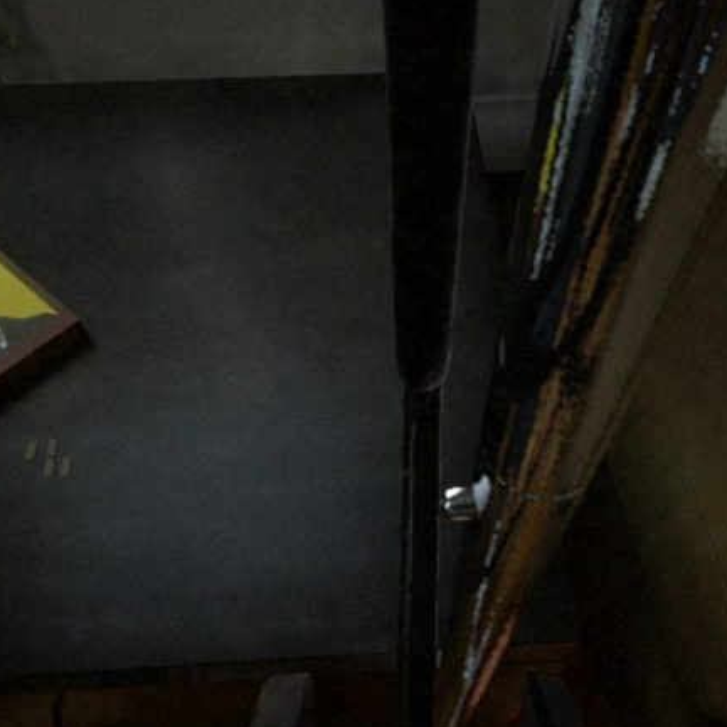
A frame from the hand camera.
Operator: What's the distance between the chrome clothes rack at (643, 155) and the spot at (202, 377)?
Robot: 18.5 inches
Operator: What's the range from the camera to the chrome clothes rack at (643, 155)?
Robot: 2.7 inches
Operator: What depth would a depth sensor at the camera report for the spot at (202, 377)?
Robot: 20.3 inches
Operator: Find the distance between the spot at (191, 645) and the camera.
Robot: 15.9 inches
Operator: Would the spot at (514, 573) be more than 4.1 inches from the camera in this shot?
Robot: Yes
